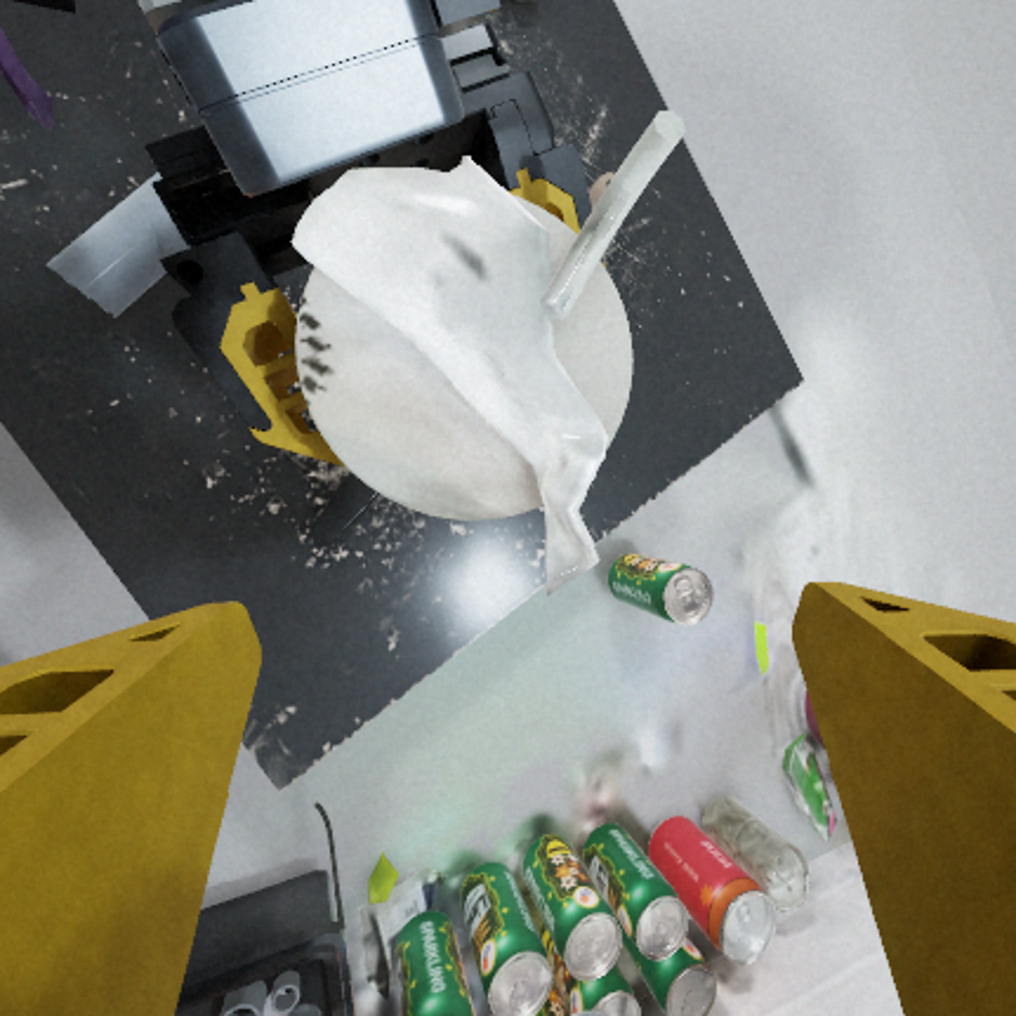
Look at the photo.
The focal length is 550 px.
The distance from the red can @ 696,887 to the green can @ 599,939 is 12.2 centimeters.
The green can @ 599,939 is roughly 6.0 centimeters across.
